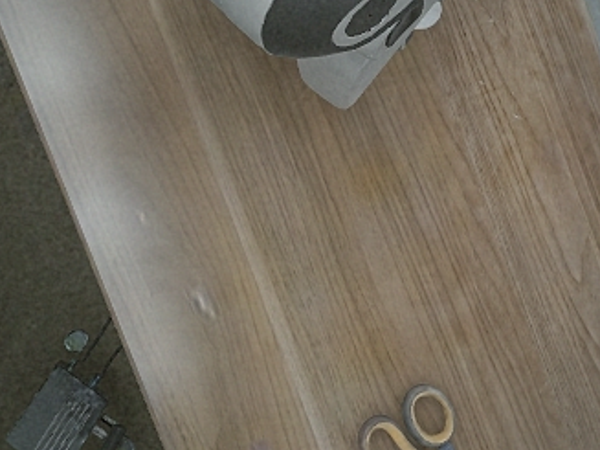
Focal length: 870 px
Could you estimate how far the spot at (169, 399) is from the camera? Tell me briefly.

Close to 67.1 cm.

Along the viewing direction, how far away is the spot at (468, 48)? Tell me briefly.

Close to 70.8 cm.

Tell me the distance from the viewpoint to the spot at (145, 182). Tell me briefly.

Roughly 66.1 cm.

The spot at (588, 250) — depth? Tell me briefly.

Looks like 73.6 cm.

